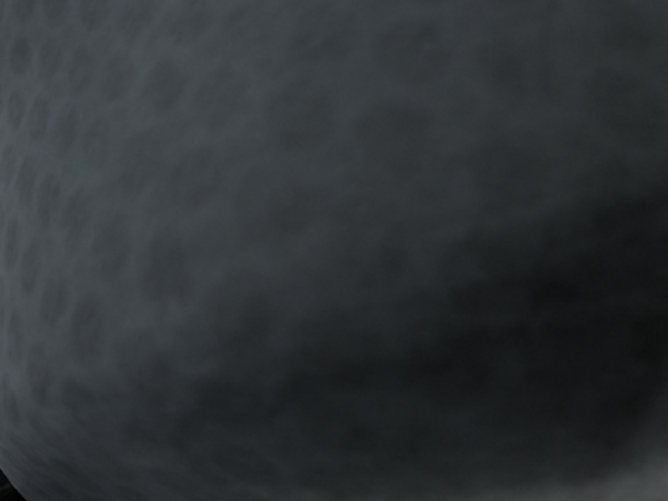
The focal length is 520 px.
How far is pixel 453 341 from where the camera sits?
1.9 centimetres

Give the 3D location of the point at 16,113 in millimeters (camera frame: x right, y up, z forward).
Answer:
(-24, 11, 34)

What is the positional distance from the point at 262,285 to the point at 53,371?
0.049ft

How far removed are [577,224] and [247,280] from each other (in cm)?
1.3

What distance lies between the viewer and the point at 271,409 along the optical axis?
0.022 meters

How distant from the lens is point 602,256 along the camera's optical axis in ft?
0.058

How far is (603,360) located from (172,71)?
0.025 meters

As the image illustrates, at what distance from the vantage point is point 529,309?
18 millimetres

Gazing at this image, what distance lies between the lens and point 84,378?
24mm

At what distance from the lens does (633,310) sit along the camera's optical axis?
0.72 inches

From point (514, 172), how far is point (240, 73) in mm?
14

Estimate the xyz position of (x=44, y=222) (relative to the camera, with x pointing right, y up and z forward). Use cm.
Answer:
(-1.8, 0.2, 2.9)

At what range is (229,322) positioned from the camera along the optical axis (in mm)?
21

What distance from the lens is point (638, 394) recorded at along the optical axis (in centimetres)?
2.0

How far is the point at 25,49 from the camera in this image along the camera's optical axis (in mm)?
33

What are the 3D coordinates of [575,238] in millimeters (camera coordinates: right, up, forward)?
(9, 0, 18)
